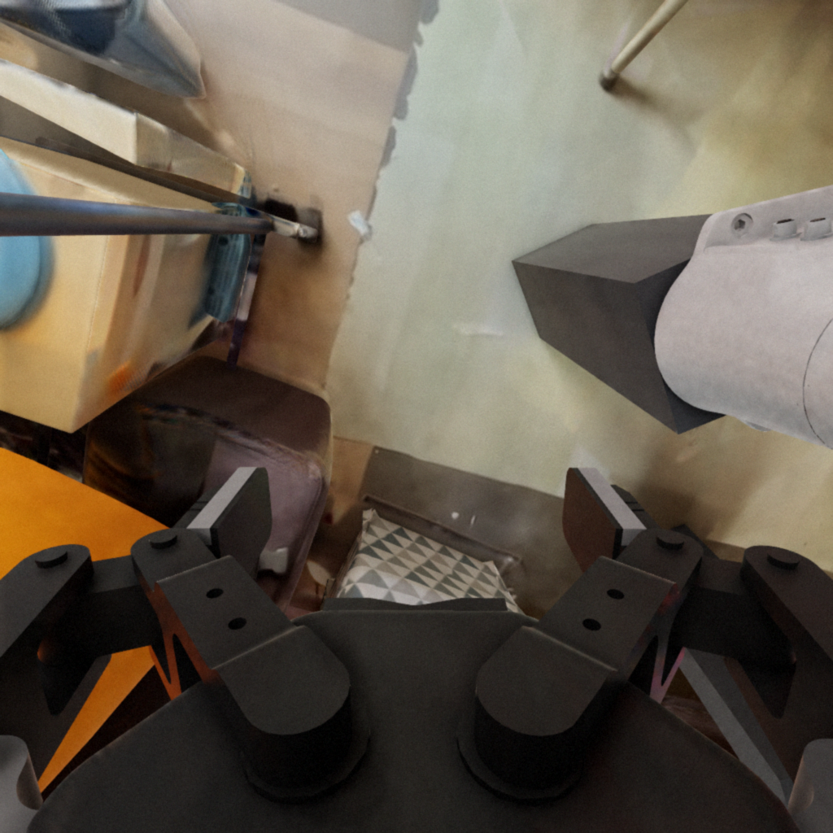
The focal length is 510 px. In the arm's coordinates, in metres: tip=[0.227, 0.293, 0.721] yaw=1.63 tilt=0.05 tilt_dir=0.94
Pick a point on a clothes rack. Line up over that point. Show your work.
Clothes rack: pixel (117, 216)
Where the gripper would land: (402, 284)
Offset right in the image: about -0.187 m
Offset up in the image: about 0.086 m
Image right, in the arm's axes = (cos(yaw), sin(yaw)) = (cos(1.63), sin(1.63)) = (-0.059, 0.998)
Image up, in the arm's axes = (-sin(yaw), cos(yaw)) = (-0.998, -0.059)
Move = offset right * image right + offset up * image up = -0.187 * (-0.059, 0.998) + 0.086 * (-0.998, -0.059) = (-0.075, -0.192) m
New position = tip + move = (0.227, 0.293) + (-0.075, -0.192) = (0.152, 0.101) m
Distance to move = sqrt((-0.075)^2 + (-0.192)^2) = 0.206 m
Lined up to begin with (within 0.02 m)? 0.206 >= 0.02, so no
